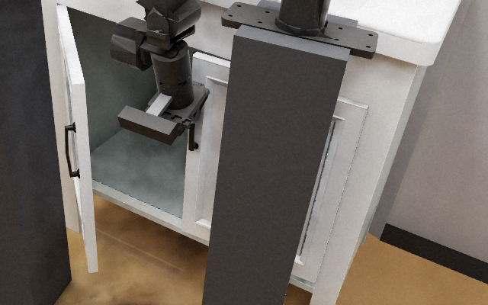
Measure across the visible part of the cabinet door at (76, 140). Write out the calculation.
Actual size ≈ 45.4 cm
Edges: (67, 11), (84, 244)
Apparent size = √((84 − 67)² + (244 − 11)²) = 234 px
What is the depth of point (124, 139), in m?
1.411
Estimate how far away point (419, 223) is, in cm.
140.2
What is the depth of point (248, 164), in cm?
73.3
